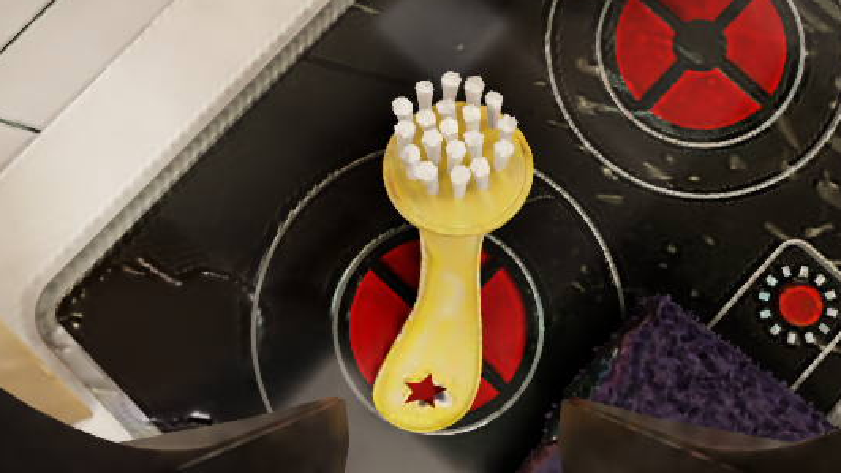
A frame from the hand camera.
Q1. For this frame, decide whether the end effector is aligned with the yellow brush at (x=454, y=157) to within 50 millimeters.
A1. yep

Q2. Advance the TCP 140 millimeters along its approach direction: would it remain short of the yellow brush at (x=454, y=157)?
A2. nope

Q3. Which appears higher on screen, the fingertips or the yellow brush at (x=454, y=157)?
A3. the yellow brush at (x=454, y=157)

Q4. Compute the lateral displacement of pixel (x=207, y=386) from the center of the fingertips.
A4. 71 millimeters left

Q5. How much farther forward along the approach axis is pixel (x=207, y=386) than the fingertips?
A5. 48 millimeters

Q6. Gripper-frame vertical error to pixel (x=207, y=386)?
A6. 41 millimeters down

